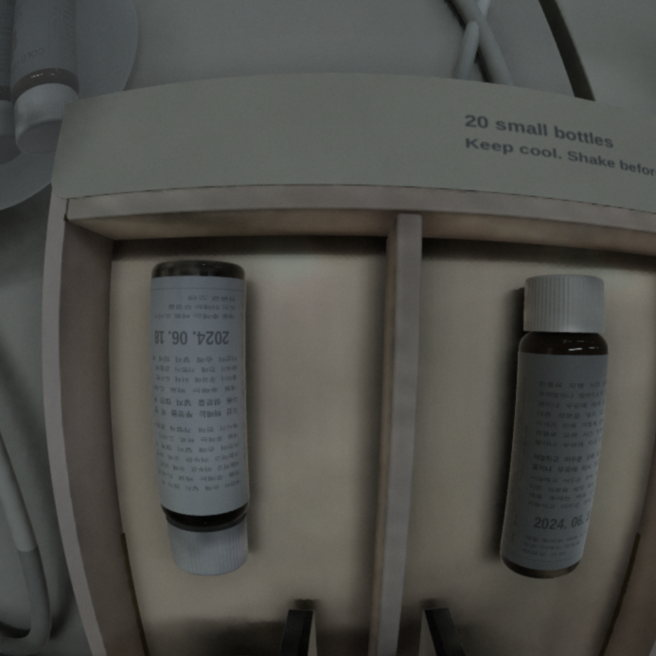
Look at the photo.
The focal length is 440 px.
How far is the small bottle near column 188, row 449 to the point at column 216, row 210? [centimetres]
They're about 5.3 centimetres apart.
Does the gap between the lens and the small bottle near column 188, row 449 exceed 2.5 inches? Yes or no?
yes
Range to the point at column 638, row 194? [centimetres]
8.5 centimetres from the camera.
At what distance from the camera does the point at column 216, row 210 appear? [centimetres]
That's 9.2 centimetres.
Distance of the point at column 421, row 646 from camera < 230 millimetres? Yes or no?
yes
